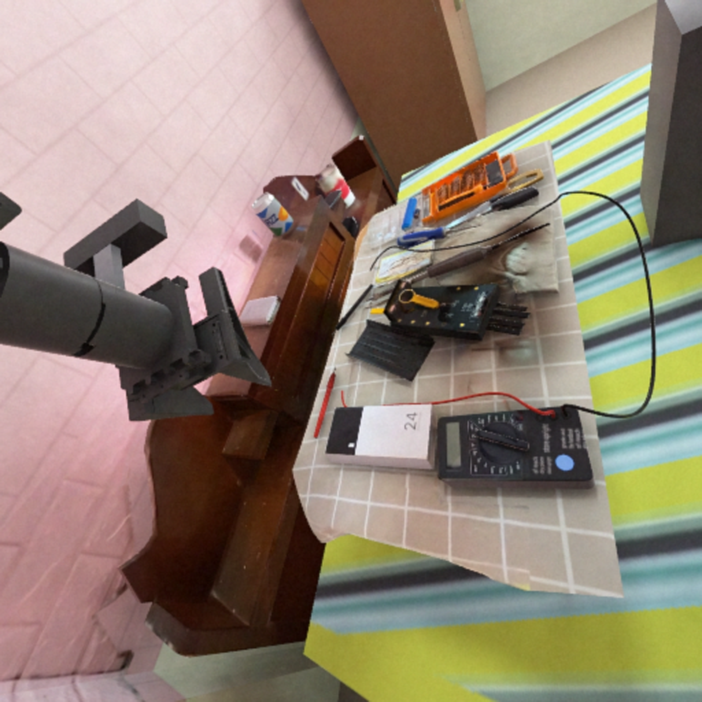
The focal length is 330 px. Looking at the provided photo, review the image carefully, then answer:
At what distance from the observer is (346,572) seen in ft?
1.810

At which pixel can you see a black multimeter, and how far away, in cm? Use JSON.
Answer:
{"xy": [534, 453], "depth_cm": 28.6}

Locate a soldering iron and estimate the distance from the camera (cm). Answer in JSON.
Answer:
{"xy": [435, 272], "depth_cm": 47.5}

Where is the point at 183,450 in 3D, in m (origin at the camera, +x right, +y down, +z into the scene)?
(-0.306, 0.181, 0.597)

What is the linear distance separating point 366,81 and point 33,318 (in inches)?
67.34

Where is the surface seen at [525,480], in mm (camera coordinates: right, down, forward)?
(149, 110, 279)

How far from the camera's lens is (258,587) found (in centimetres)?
55.9

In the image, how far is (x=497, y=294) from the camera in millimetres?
409

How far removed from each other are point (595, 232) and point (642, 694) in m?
0.677

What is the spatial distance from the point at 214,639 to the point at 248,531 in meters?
0.168

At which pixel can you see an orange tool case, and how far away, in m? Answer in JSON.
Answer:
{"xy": [498, 180], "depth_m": 0.512}

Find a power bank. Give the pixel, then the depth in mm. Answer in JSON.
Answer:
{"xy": [261, 310], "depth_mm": 675}

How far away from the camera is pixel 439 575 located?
480 millimetres

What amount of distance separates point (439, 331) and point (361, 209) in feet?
2.583

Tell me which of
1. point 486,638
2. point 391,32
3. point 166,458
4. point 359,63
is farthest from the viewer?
point 359,63

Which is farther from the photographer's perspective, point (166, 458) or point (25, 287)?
point (166, 458)

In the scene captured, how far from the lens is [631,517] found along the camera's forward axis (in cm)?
40.5

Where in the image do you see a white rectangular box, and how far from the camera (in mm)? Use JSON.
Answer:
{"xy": [395, 442], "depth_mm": 358}

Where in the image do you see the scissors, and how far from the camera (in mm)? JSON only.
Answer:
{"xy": [503, 202], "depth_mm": 483}

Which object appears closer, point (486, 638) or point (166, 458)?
point (486, 638)

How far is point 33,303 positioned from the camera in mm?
181

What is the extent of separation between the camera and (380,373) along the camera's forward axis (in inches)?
17.93

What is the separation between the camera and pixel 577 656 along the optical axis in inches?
14.57
